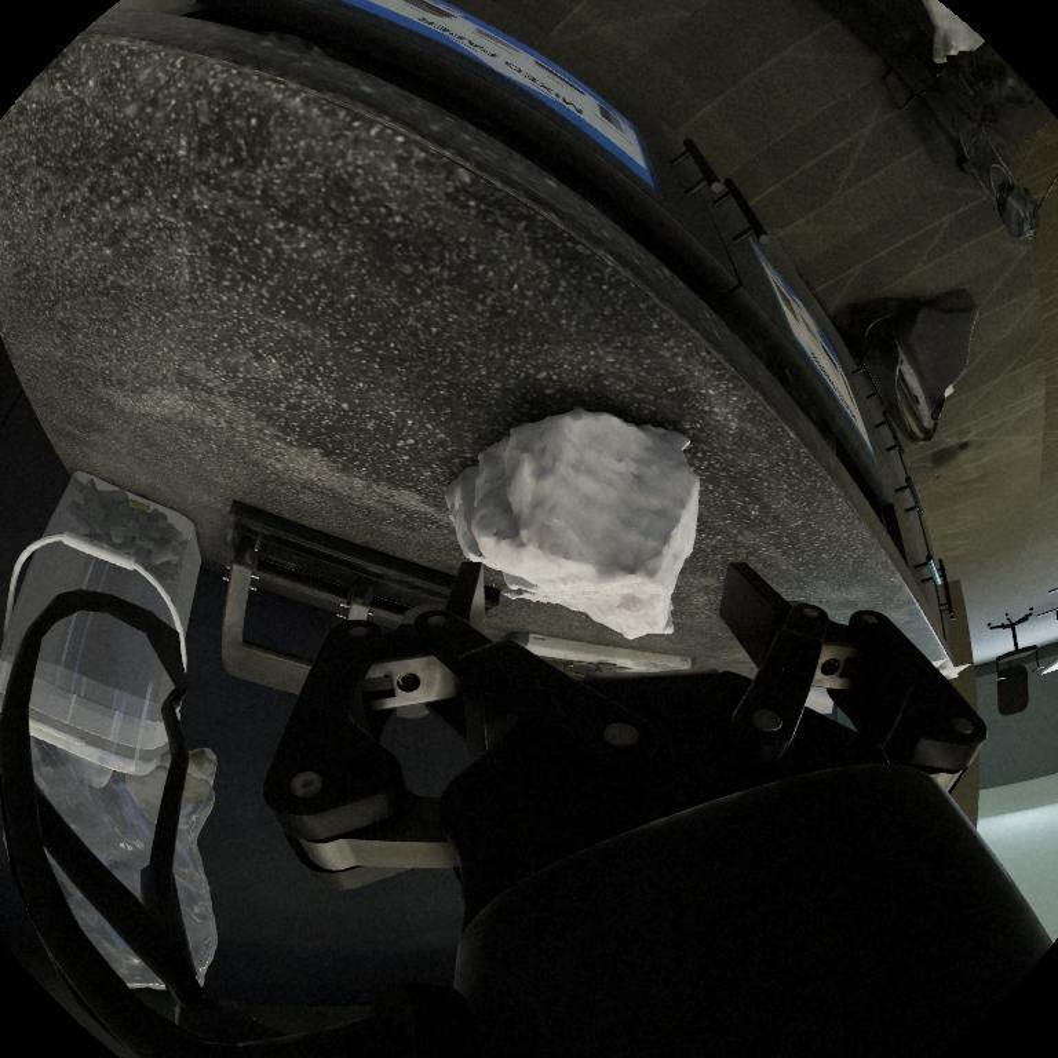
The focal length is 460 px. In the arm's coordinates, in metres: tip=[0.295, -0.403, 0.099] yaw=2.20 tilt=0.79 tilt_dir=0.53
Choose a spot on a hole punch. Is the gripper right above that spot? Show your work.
Hole punch: at (256, 532)
Where the gripper would land: (606, 417)
Offset right in the image ≈ -0.260 m
Offset up in the image ≈ -0.148 m
Image right, in the arm's axes = (cos(yaw), sin(yaw)) = (cos(2.20), sin(2.20)) = (-0.589, 0.808)
Image up, in the arm's axes = (-sin(yaw), cos(yaw)) = (-0.808, -0.589)
Move = offset right * image right + offset up * image up = -0.260 * (-0.589, 0.808) + (-0.148) * (-0.808, -0.589) = (0.273, -0.123) m
Goal = tip + move = (0.295, -0.403) + (0.273, -0.123) = (0.568, -0.526) m
Distance to move = sqrt(0.273^2 + (-0.123)^2) = 0.299 m
Lined up (within 0.02 m)? 0.299 >= 0.02, so no
